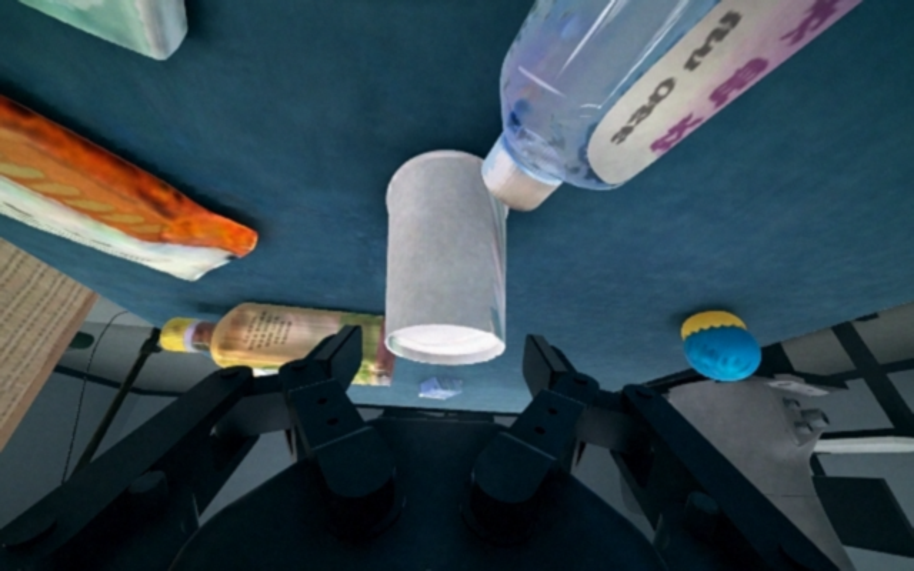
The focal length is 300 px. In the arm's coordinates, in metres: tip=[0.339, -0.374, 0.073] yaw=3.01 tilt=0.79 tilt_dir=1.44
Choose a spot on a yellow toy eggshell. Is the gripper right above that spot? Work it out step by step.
Yellow toy eggshell: at (706, 323)
Spot straight below the gripper: (450, 229)
Error right in the image ≈ 0.227 m
Error up in the image ≈ -0.088 m
Image right, in the arm's axes = (cos(yaw), sin(yaw)) = (cos(3.01), sin(3.01)) = (-0.991, 0.131)
Image up, in the arm's axes = (-sin(yaw), cos(yaw)) = (-0.131, -0.991)
Move = error right × image right + error up × image up = 0.227 × (-0.991, 0.131) + (-0.088) × (-0.131, -0.991) = (-0.213, 0.117) m
New position = tip + move = (0.339, -0.374) + (-0.213, 0.117) = (0.126, -0.257) m
Length of the move = √((-0.213)² + 0.117²) = 0.243 m
Lined up (within 0.02 m)? 0.243 ≥ 0.02, so no
